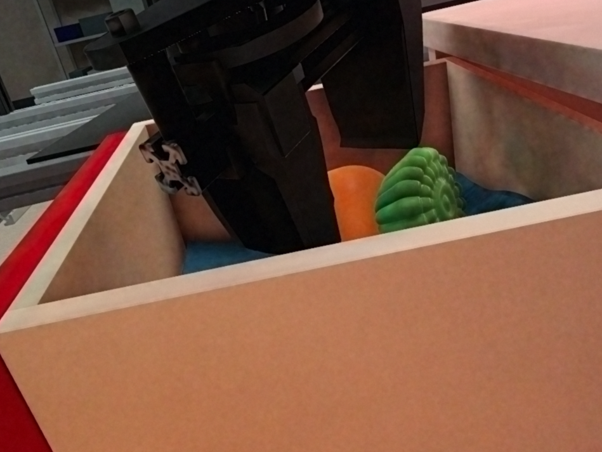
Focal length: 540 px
[request] Identify whichever of the surface at [424, 155] and the surface at [203, 441] lies farther from the camera. Answer in a sentence.
[reply] The surface at [424, 155] sits farther back.
[request] Give me the depth of the surface at [522, 283]. [inches] A rough figure will do. Tell me briefly.
[reply] Roughly 3in.
[request] Looking at this photo, would you say the surface at [125, 289] is nearer to the camera than the surface at [321, 98]? Answer yes or no.
[reply] Yes.
[request] So how far away from us is the surface at [127, 167] in this picture, in inches? A rough figure will do. Answer in a sentence.
[reply] That's 6in.
[request] How far away from the viewer does the surface at [370, 64] sit, in inches? A rough figure will do. Answer in a sentence.
[reply] It's roughly 6in from the lens.
